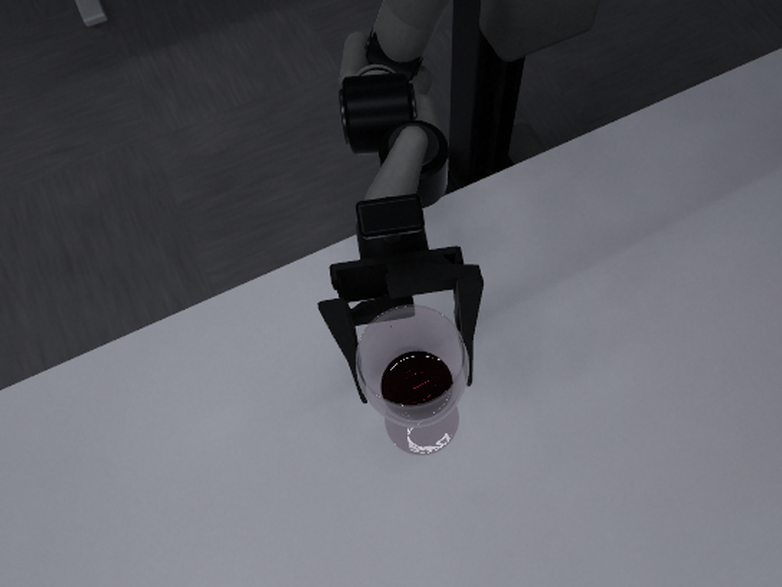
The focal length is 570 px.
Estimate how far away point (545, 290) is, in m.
0.684
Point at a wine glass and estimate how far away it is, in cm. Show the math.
Pixel: (413, 406)
Edges: (357, 379), (467, 379)
Span in pixels = 467 − 357 = 110 px
True span ≈ 7.5 cm
Depth = focal length × true span / span in pixels = 570 × 7.5 / 110 = 38.9 cm
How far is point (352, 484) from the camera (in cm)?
60.3
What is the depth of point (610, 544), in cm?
58.8
